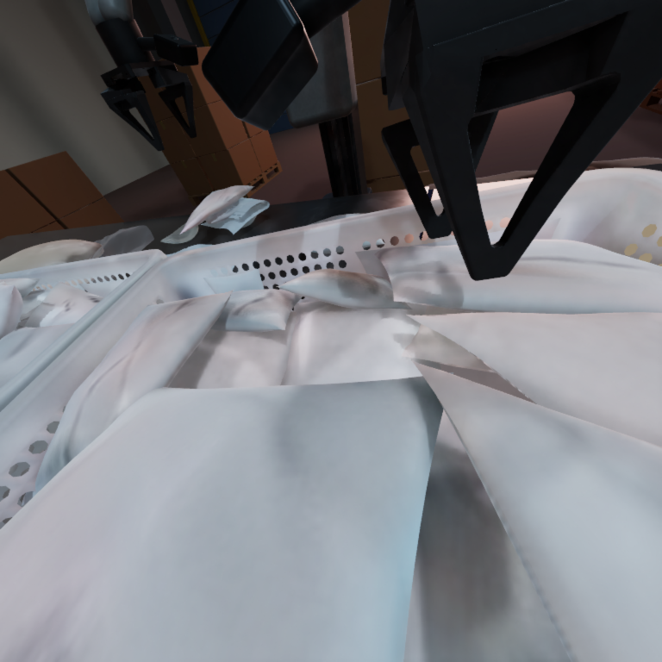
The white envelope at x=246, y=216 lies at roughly 55 centimetres from the camera.
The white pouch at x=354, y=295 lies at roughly 18 centimetres from the camera.
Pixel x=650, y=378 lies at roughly 8 centimetres from the camera.
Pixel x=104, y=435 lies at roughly 11 centimetres from the camera.
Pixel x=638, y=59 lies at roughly 6 centimetres from the camera.
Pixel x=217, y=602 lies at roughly 5 centimetres from the camera.
